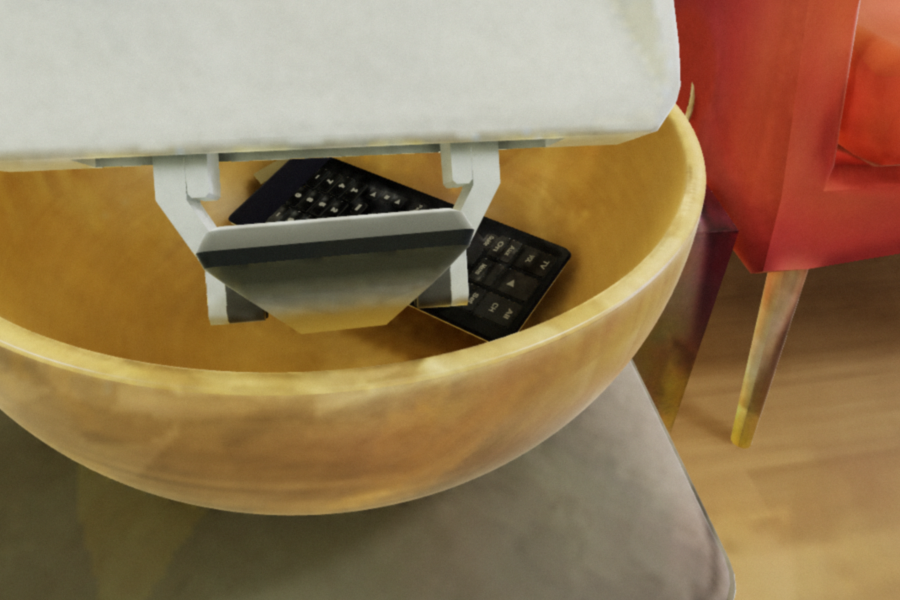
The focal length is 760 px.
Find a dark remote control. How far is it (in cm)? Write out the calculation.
Pixel: (341, 252)
Edges: (223, 283), (451, 264)
Size in pixels = √((451 - 223)² + (283 - 264)²) = 229 px
Actual size ≈ 4.0 cm
Distance from the camera = focal length · actual size / size in pixels = 760 · 4.0 / 229 = 13.3 cm
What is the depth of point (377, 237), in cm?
12.8
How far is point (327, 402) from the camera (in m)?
0.174
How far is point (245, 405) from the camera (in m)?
0.172
